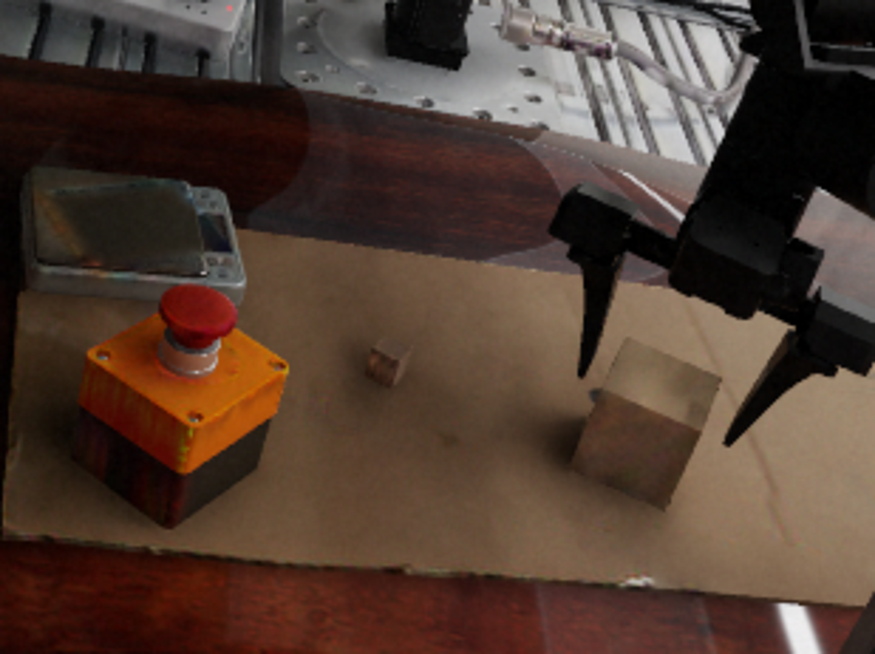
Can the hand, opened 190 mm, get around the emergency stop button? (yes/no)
Yes.
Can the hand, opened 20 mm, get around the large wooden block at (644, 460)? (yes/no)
No.
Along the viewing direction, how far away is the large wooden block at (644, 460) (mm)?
909 mm.
